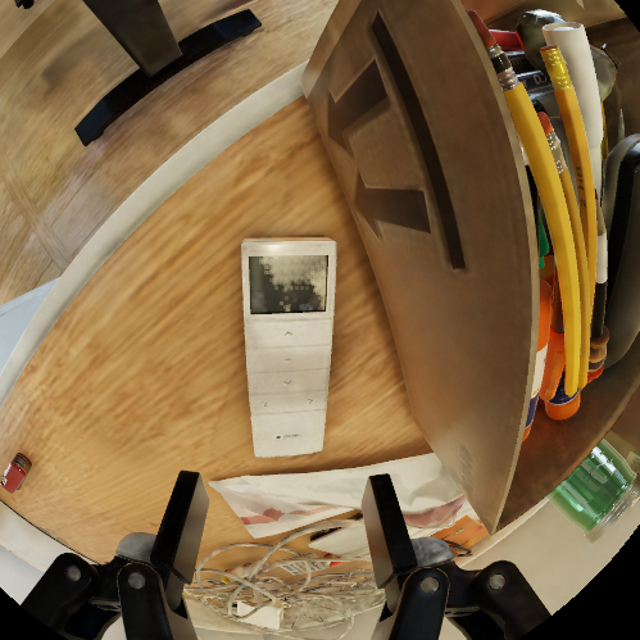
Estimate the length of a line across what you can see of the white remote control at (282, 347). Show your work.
Real size: about 4.1 cm
Edges: (245, 347), (330, 347)
Size in the image = 330 - 245 = 85 px
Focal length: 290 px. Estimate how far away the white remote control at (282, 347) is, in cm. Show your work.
Distance from the camera = focal length * real size / size in the image = 290 * 4.1 / 85 = 14.0 cm
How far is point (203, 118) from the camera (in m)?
0.749
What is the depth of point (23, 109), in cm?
61.0
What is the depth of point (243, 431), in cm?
16.6
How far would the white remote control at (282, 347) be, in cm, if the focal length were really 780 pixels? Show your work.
Distance from the camera = focal length * real size / size in the image = 780 * 4.1 / 85 = 37.6 cm
